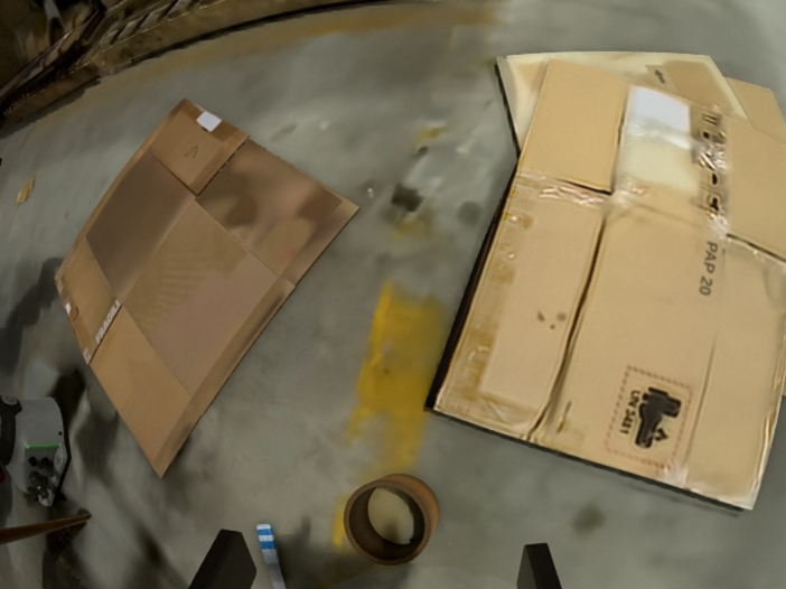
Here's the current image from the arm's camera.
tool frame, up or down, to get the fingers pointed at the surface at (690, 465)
down
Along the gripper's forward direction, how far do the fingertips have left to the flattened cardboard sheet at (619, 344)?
about 27.8 cm
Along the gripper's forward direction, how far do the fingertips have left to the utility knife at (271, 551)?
about 22.0 cm
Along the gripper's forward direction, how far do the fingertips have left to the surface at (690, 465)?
about 19.6 cm
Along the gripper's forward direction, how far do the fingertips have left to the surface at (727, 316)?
about 26.8 cm
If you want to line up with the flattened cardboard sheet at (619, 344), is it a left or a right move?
right
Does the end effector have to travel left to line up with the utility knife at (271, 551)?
yes
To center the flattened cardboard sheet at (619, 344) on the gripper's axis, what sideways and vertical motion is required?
21.6 cm to the right / 3.7 cm down
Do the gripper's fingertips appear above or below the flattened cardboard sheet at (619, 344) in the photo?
below
